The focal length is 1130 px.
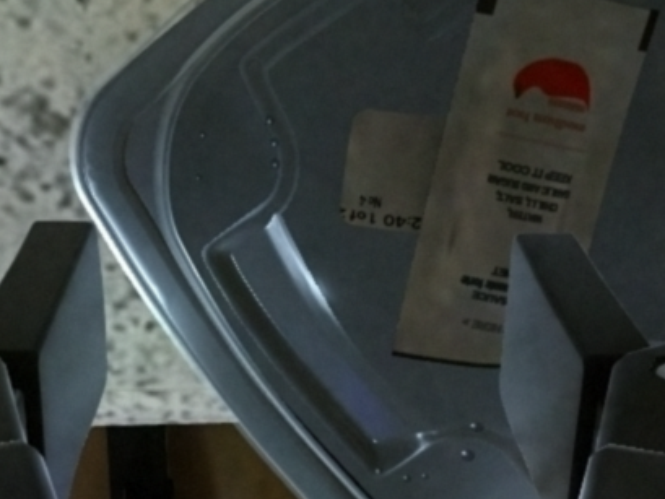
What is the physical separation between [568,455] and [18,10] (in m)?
0.224

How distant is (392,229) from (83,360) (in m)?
0.126

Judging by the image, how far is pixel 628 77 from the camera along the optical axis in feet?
0.801

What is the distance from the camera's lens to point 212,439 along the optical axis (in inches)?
48.36

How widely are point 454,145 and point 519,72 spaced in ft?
0.066

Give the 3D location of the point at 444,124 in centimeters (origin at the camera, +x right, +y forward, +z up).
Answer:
(2.4, 24.4, 2.7)

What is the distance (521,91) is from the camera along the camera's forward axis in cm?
23.9

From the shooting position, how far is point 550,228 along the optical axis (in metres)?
0.247

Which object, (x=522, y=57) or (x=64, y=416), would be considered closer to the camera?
(x=64, y=416)

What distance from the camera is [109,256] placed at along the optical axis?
0.308 metres

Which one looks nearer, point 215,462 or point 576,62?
point 576,62

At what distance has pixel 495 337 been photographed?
9.84 inches

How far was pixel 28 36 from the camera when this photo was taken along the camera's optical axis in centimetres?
29.3

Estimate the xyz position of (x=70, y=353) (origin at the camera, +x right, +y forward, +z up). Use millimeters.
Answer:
(-28, 121, -11)

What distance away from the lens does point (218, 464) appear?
1235 mm

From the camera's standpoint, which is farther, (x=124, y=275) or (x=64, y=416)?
(x=124, y=275)

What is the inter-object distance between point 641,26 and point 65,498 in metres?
0.171
